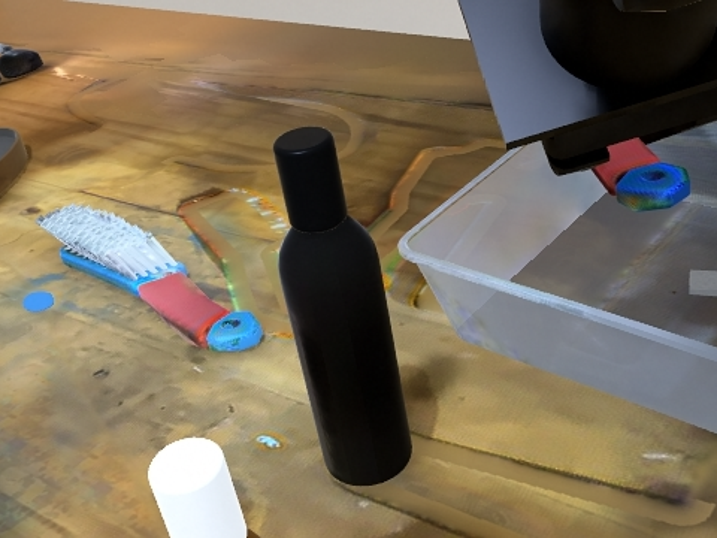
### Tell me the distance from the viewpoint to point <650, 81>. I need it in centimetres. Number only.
31.5

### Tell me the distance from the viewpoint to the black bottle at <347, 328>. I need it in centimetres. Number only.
35.3

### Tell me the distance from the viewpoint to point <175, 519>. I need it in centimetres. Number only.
26.6

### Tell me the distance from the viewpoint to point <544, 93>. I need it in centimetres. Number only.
32.5

